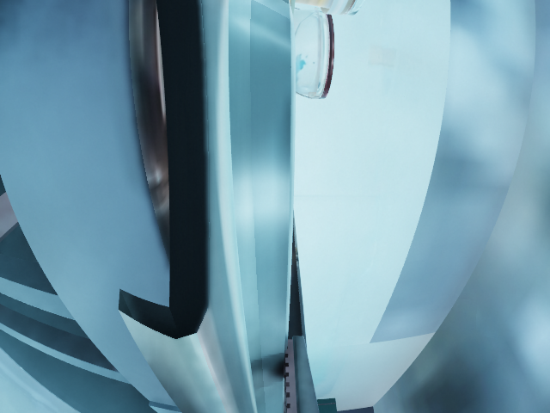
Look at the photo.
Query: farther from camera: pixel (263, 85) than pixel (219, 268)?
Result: yes
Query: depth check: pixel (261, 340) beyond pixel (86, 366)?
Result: no
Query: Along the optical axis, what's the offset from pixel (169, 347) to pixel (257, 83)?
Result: 2.9 cm
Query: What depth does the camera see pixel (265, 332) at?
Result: 7.1 cm
